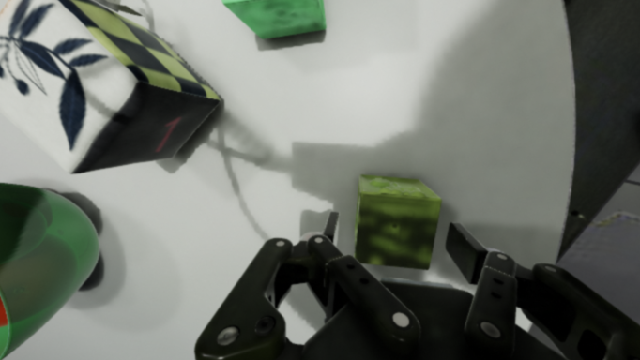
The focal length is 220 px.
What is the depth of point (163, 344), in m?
0.259
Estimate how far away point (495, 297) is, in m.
0.076
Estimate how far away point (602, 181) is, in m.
0.888
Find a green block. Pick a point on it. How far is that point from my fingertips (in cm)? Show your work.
Where the fingertips would meet: pixel (391, 224), depth ~ 16.6 cm
Green block: pixel (406, 237), depth ~ 15.1 cm
Ahead = object depth - fingertip depth = 15.1 - 16.6 = -1.5 cm
Right of the fingertips ~ 0.8 cm
Down from the fingertips ~ 0.7 cm
Total distance = sqrt(ahead**2 + right**2 + down**2) = sqrt((-1.5)**2 + 0.8**2 + 0.7**2) = 1.8 cm
